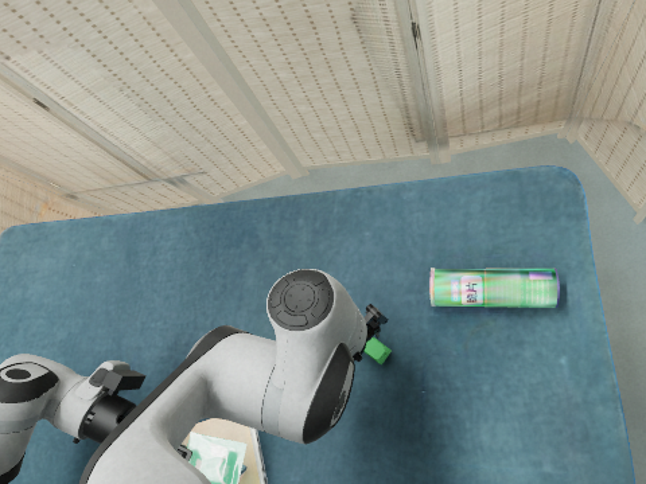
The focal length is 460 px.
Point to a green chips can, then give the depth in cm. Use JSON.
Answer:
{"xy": [528, 283], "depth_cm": 74.7}

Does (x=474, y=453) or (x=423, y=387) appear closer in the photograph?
(x=474, y=453)

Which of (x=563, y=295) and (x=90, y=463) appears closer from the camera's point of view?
(x=90, y=463)

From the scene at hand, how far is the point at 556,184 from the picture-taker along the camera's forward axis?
85.3 cm

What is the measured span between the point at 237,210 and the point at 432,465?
654 millimetres

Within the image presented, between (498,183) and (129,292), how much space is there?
0.832m

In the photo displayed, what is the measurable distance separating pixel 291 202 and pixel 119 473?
0.747 metres

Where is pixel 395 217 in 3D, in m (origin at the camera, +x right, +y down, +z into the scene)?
(0.148, -0.050, 0.935)

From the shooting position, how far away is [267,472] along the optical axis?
2.768 feet

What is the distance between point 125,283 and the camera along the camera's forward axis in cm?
108.7

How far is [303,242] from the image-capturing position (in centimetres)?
98.0

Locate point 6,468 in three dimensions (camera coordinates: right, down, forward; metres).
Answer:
(-0.467, 0.336, 0.720)

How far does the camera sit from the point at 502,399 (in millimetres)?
760

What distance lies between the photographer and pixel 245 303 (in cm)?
97.4

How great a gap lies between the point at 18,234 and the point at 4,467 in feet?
2.317

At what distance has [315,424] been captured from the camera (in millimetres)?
467

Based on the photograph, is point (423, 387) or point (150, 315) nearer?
point (423, 387)

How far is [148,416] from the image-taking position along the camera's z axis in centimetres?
40.2
